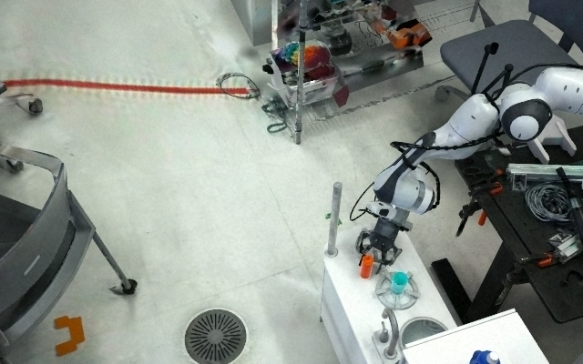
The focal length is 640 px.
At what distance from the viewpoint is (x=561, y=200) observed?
187.9cm

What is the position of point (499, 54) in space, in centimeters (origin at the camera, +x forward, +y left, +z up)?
(266.0, -86.8, 53.4)

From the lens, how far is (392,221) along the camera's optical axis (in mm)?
1957

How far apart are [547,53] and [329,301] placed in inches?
56.16

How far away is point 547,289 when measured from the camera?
172.0 cm

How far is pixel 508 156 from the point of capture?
201.9cm

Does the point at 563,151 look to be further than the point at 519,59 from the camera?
No

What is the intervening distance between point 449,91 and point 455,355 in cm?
191.5

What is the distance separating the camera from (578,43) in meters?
2.593

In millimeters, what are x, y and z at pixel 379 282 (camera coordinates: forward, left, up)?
(2005, -276, -316)

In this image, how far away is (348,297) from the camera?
6.511 feet

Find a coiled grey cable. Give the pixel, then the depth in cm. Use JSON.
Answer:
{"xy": [568, 217], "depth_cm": 183.7}

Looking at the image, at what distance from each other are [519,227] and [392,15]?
58.04 inches

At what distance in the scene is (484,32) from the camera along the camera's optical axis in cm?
275.6

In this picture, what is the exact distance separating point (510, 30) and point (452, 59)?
335 millimetres

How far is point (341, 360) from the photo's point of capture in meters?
2.224

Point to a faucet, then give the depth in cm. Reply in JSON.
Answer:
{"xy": [390, 352], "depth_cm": 182.8}

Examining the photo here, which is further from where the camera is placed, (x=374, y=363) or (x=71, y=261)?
(x=71, y=261)

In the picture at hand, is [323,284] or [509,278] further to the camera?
[323,284]
